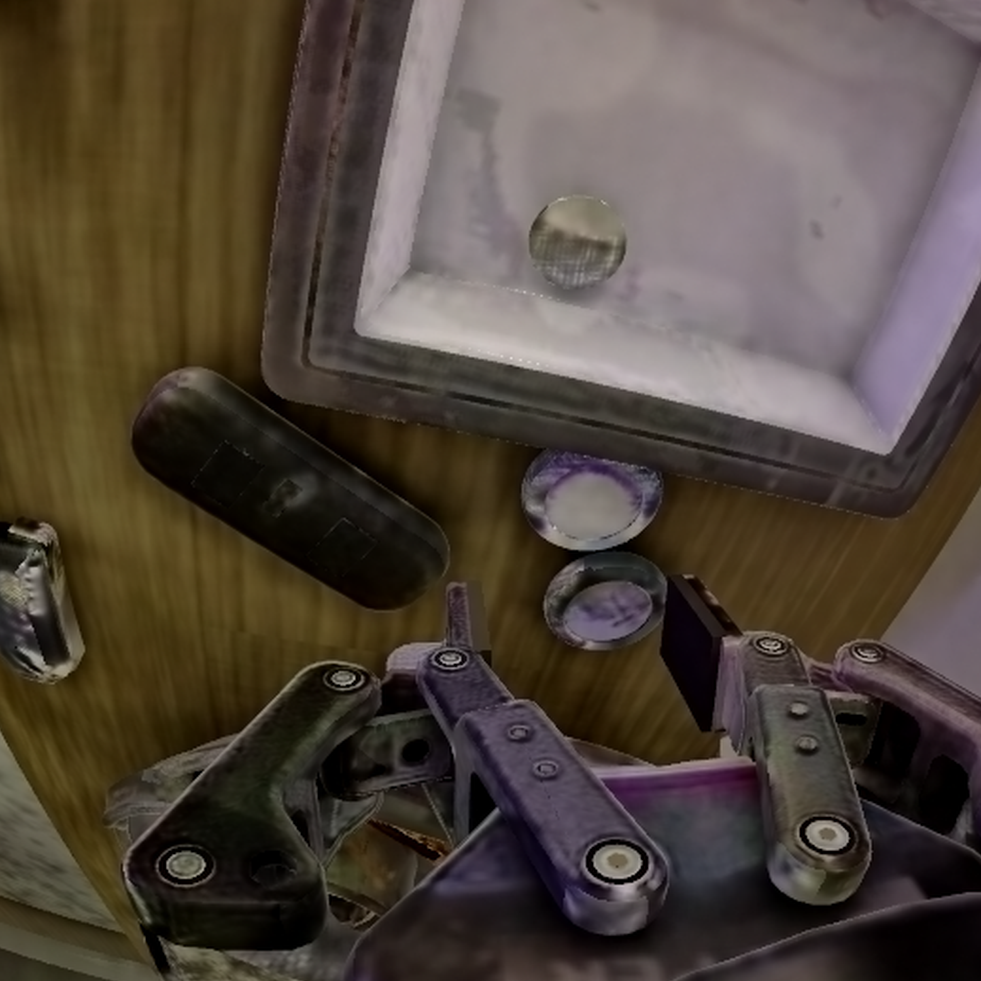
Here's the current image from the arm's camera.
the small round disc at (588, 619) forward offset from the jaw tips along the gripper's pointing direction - 3.3 cm
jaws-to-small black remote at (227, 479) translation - left: 8.5 cm, up: 3.0 cm, forward: 1.3 cm
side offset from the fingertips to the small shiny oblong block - left: 16.3 cm
